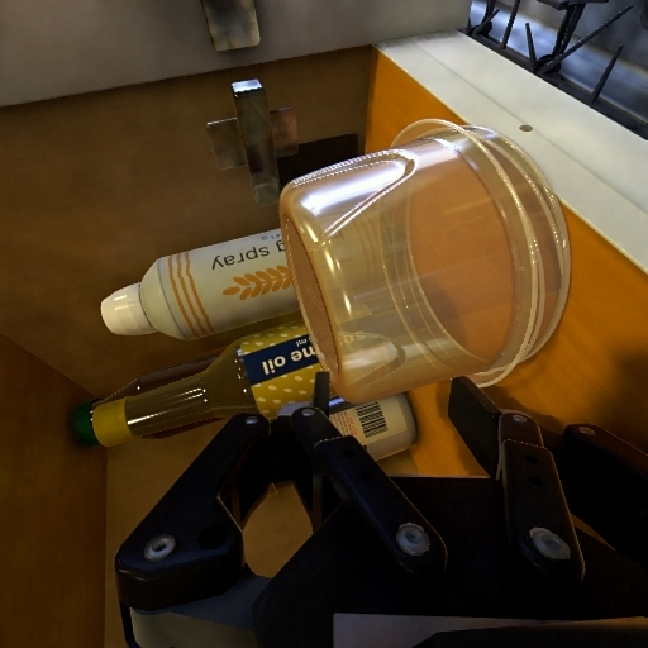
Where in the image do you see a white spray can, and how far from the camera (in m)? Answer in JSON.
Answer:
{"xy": [191, 280], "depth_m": 0.199}

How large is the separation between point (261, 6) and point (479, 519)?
21.0cm

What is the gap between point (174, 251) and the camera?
0.246m

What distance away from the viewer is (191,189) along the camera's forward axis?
0.215m

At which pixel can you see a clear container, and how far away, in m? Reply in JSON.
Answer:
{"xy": [422, 290], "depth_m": 0.104}

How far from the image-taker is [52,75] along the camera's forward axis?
14.7cm

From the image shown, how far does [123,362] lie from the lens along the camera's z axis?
325mm

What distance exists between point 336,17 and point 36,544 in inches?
14.22

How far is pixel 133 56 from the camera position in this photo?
151mm

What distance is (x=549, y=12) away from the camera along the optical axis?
25.54 inches

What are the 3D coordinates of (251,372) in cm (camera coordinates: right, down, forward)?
(-4.7, 3.2, 22.1)

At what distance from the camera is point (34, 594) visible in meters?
0.216

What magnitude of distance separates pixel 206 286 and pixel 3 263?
134 mm

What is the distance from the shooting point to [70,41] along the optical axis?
141 mm

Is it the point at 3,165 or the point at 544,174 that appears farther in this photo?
the point at 3,165

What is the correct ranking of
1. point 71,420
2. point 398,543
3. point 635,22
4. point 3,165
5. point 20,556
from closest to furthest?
point 398,543 < point 3,165 < point 20,556 < point 71,420 < point 635,22

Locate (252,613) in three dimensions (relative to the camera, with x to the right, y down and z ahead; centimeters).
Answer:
(-1.3, 5.2, 6.2)

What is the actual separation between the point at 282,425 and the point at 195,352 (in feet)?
0.850

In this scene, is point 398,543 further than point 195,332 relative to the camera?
No
